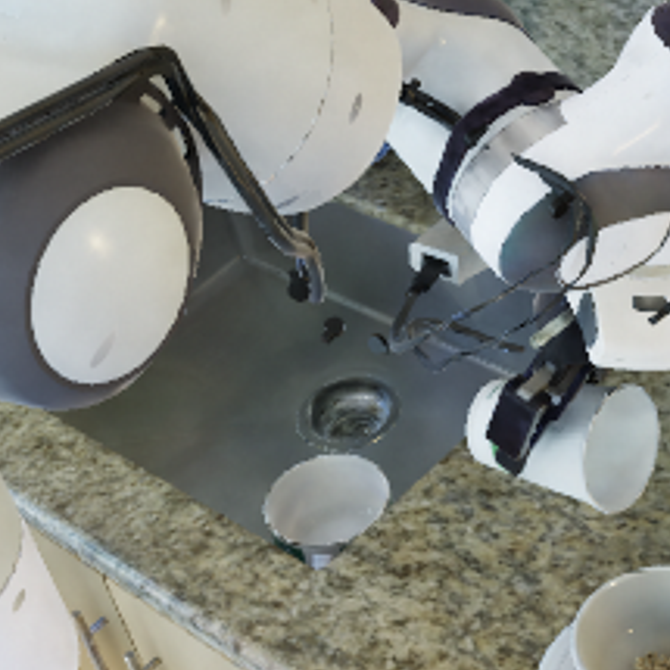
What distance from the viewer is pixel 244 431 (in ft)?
5.615

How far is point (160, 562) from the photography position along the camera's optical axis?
134.6cm

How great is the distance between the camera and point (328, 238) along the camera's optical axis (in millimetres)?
1789

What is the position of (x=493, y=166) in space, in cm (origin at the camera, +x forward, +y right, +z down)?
(84.8, 8.2, -8.6)

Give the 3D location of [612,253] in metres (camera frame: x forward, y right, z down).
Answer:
(0.864, 0.146, -0.042)

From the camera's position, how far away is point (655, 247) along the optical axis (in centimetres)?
88.6

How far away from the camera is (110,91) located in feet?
1.732

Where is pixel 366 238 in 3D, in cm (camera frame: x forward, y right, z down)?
(173.6, 3.3, -10.2)

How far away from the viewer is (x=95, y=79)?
0.524 meters

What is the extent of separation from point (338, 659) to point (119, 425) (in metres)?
0.602

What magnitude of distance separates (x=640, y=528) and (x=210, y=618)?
350 mm

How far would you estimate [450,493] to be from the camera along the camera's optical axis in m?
1.340

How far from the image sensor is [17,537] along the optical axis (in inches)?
24.31

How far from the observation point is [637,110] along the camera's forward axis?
84.4 centimetres
